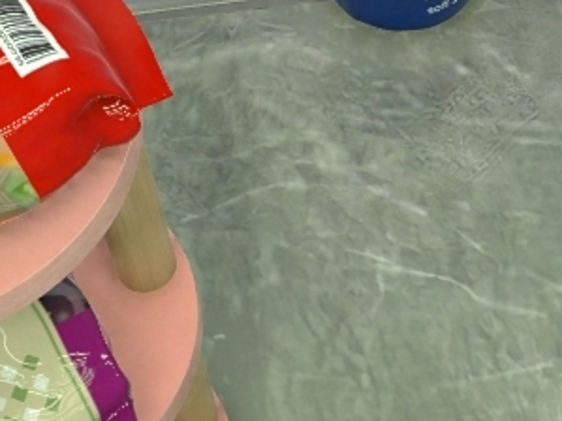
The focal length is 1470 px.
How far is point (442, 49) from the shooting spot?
103.6cm

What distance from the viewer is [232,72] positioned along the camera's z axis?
1040 millimetres

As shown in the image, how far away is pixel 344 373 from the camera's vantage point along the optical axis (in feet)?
2.97

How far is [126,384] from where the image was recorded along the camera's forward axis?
643 mm

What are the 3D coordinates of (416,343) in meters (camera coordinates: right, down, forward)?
(0.084, 0.082, 0.913)

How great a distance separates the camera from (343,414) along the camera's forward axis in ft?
2.92

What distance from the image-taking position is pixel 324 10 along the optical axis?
1.06 metres

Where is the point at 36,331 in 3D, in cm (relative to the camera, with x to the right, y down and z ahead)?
(-10.5, 5.2, 64.2)

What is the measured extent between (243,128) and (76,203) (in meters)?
0.47

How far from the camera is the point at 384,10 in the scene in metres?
1.03

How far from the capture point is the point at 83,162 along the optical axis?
0.53m

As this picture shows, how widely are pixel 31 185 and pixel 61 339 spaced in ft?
0.44

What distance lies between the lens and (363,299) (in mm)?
932

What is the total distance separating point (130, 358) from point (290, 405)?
0.22 m

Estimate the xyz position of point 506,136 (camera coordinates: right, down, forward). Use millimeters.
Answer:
(153, -50, 991)

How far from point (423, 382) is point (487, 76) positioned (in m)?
0.24
